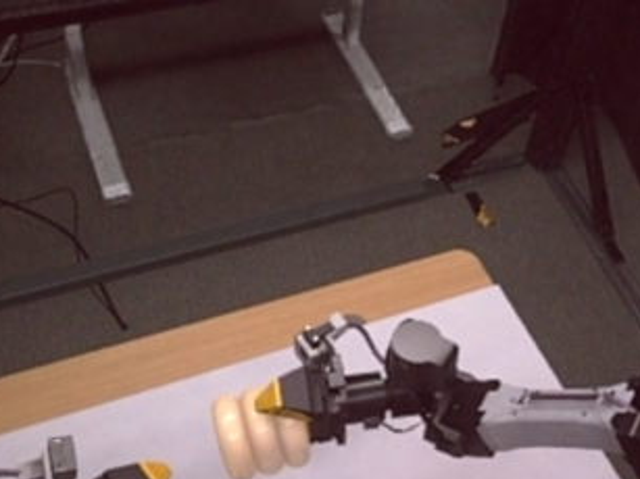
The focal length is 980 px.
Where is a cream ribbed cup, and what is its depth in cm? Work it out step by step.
Location: (265, 446)
Edge pixels: (250, 387), (271, 474)
Apparent size = √((271 - 250)² + (474 - 387)²) = 89 px
Real size ≈ 10.1 cm
Depth = focal length · real size / apparent size = 980 · 10.1 / 89 = 111.2 cm
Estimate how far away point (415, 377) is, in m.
1.06
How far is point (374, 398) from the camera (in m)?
1.09
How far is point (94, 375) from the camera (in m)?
1.40
